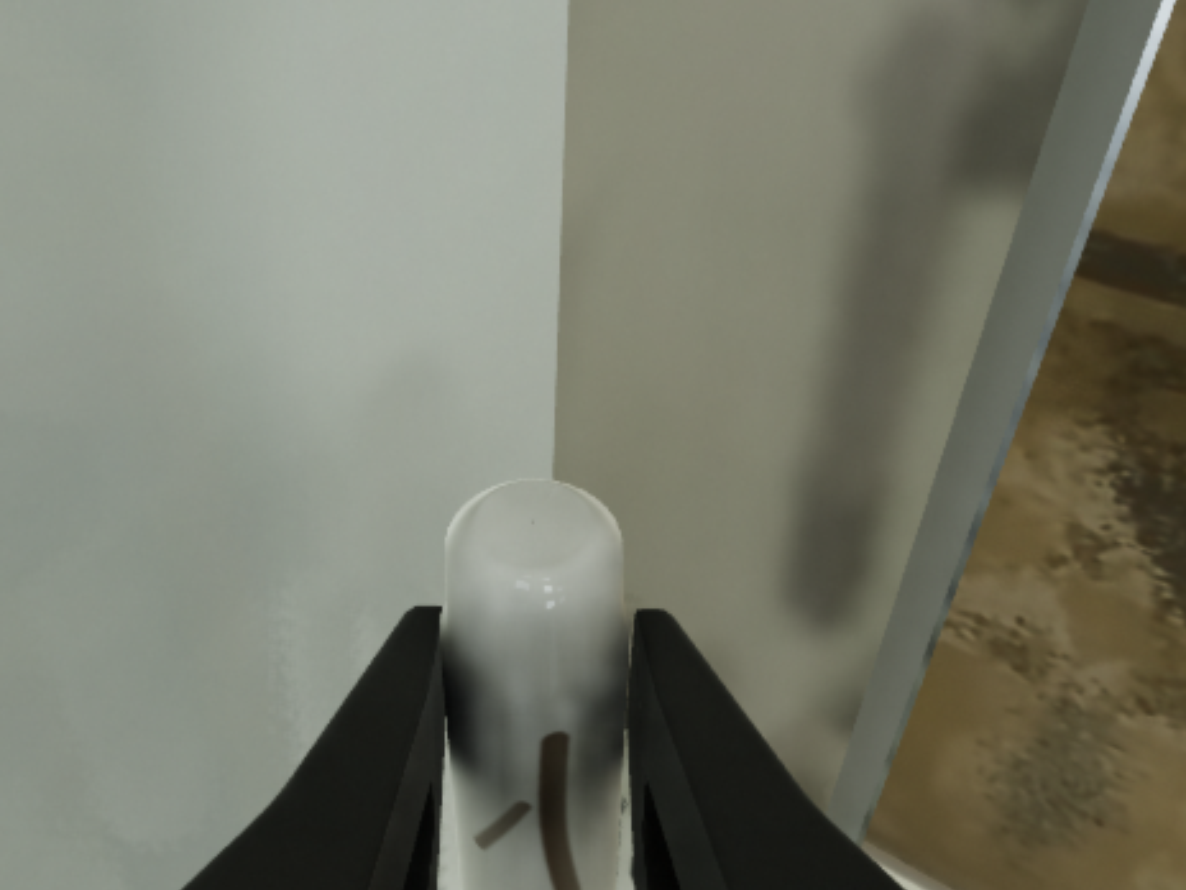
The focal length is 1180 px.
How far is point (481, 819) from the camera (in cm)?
10.9
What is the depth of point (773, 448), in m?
0.16
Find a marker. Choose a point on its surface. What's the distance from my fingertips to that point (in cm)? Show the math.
Where the fingertips would meet: at (538, 657), depth ~ 11.0 cm
Marker: at (535, 538), depth ~ 9.3 cm
Ahead = object depth - fingertip depth = 9.3 - 11.0 = -1.7 cm
Right of the fingertips ~ 0.0 cm
Down from the fingertips ~ -1.4 cm
Distance = sqrt(ahead**2 + right**2 + down**2) = sqrt((-1.7)**2 + 0.0**2 + (-1.4)**2) = 2.2 cm
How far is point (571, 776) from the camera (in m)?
0.10
